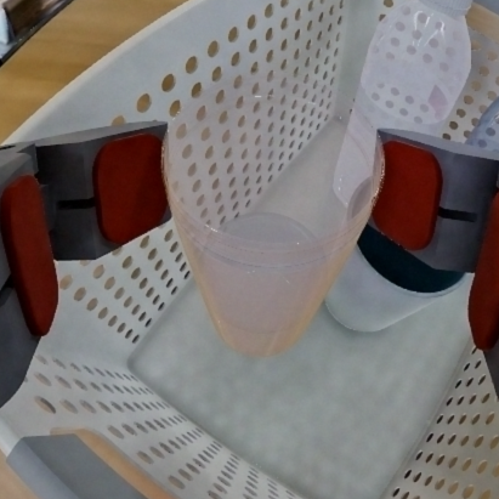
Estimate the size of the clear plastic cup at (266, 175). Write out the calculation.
Real size ≈ 9.1 cm
Edge pixels: (201, 293), (320, 80)
Size in pixels = sqrt((320 - 201)^2 + (293 - 80)^2) = 244 px
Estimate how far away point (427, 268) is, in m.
0.259
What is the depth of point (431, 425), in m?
0.258
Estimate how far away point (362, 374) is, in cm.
28.3
